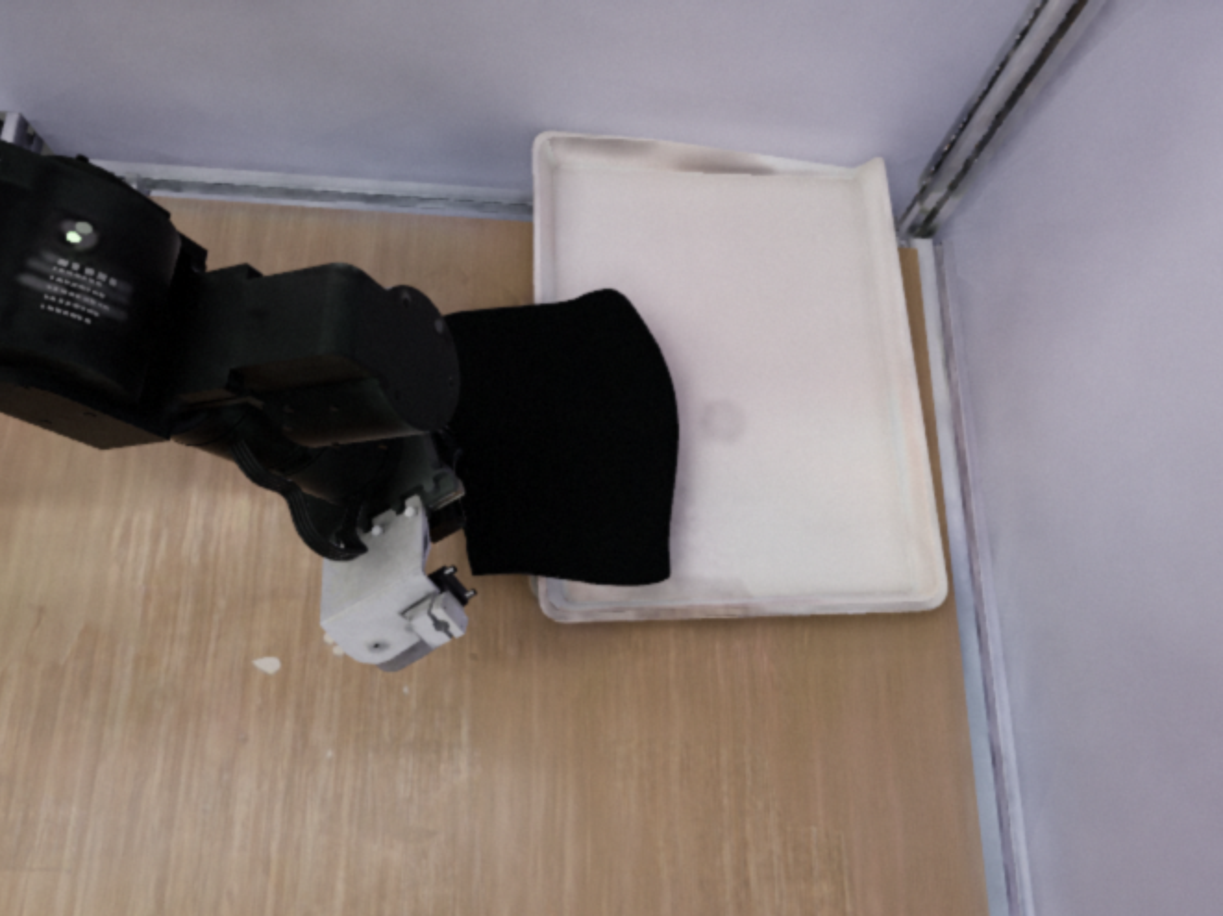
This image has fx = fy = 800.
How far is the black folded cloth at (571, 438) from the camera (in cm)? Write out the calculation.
Real size: about 14.6 cm
Endpoints: (459, 443), (678, 435)
Size in pixels = sqrt((678 - 459)^2 + (443 - 435)^2) = 219 px
Depth = focal length * real size / size in pixels = 800 * 14.6 / 219 = 53.3 cm
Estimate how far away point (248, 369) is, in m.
0.283
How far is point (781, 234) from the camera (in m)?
0.663
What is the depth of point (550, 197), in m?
0.638
